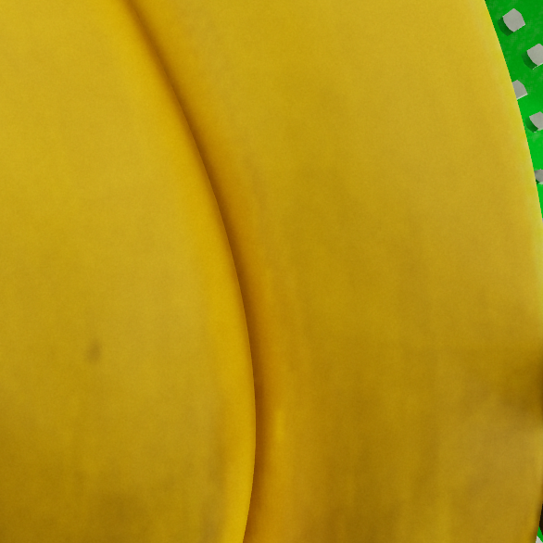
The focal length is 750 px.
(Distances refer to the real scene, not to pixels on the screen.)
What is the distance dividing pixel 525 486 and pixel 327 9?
0.163ft

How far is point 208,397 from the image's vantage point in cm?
6.2

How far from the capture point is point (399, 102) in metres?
0.065

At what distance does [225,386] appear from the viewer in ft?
0.211

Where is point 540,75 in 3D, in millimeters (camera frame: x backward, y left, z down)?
(-128, -46, -34)

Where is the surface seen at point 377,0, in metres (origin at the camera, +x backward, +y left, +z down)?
(-0.065, -0.009, -0.024)

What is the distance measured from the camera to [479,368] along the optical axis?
71 mm

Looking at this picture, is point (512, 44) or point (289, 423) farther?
point (512, 44)

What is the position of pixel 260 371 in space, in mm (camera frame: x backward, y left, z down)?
(-71, 1, 9)

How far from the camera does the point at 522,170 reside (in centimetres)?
7.3

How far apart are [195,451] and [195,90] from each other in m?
0.031

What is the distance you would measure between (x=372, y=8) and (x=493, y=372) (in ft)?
0.115

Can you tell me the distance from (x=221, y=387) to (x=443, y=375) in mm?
21

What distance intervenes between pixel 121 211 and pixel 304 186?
0.016 metres

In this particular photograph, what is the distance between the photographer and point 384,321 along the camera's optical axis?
2.66 inches

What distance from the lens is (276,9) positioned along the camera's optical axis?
0.208ft

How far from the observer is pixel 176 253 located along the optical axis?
6.2 centimetres

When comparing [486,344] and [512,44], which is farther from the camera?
[512,44]

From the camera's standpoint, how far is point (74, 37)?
6.4 centimetres

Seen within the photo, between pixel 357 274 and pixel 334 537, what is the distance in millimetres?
25
